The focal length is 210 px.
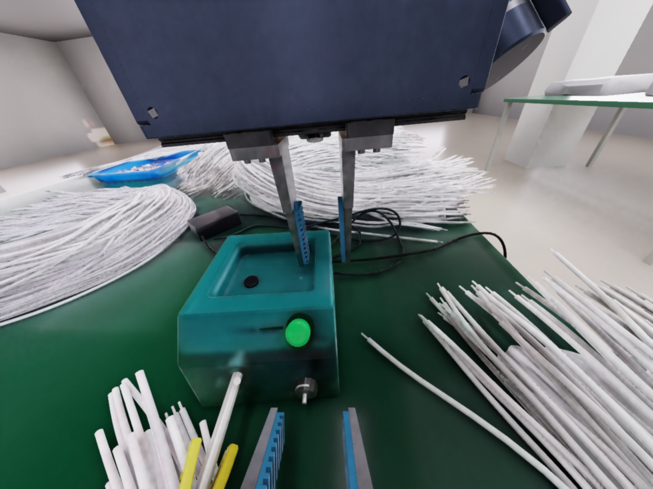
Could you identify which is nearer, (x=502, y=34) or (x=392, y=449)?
(x=392, y=449)

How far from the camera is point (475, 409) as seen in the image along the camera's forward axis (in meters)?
0.139

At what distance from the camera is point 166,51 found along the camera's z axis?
0.284 ft

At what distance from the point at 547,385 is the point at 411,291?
0.109 m

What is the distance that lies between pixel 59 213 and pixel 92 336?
453 millimetres

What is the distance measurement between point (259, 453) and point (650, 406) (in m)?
0.194

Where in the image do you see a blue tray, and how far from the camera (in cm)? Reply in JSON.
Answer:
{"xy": [112, 175], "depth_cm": 69.0}

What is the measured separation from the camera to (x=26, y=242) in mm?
229

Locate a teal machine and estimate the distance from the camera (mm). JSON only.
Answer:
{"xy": [255, 357], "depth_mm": 133}

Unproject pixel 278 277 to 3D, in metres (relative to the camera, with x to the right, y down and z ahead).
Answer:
(-0.039, 0.027, 0.176)

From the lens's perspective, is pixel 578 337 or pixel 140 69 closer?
pixel 140 69

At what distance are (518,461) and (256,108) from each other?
9.02 inches

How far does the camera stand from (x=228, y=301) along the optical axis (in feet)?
0.470

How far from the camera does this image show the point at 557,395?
0.139m

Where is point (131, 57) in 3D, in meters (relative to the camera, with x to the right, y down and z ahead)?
(-0.080, -0.077, 0.088)

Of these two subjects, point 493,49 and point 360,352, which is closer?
point 493,49

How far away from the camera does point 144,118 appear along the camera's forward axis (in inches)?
3.94

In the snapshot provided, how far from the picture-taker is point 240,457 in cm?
12.9

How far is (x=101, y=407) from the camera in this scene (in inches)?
6.21
